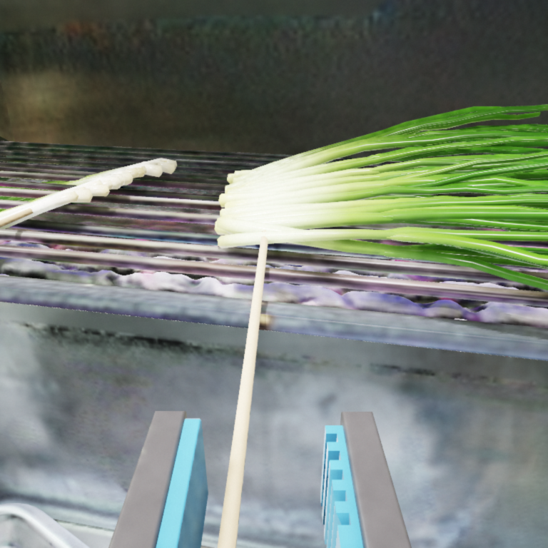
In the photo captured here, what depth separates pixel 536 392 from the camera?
0.202 meters

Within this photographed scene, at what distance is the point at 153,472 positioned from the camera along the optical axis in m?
0.078

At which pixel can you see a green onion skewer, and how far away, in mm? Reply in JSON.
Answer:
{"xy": [342, 190], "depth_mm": 226}

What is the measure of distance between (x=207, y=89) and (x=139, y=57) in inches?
3.83

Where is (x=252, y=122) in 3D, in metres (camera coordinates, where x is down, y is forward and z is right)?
(-0.204, 0.650, -0.028)

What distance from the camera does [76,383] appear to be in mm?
247

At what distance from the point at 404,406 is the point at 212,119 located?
1.756 ft

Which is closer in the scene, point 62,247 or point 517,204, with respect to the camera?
point 517,204

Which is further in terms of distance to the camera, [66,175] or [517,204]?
[66,175]

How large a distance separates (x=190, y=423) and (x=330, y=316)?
0.103m

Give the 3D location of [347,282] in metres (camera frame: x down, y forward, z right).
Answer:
(0.003, 0.202, 0.031)

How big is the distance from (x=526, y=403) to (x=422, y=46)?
502 millimetres

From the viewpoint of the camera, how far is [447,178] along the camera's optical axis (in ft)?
0.695

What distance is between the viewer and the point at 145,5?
0.605m

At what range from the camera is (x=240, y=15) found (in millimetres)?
593

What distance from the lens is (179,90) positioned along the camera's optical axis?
646mm

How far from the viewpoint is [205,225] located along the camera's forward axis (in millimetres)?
389
